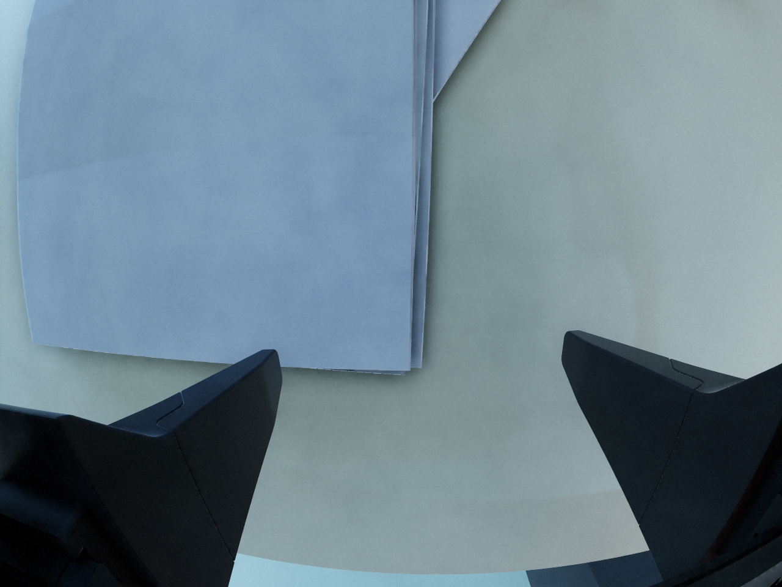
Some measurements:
In the pointing direction, the distance still to close between the jaws and the spot at pixel column 343, row 59 is sixty millimetres.
The z-distance from the camera to the spot at pixel column 88, row 102 is one hundred thirty-eight millimetres.
To point right at the spot at pixel column 116, row 112, I need to shift one hundred thirty-three millimetres left and eighty-five millimetres up.
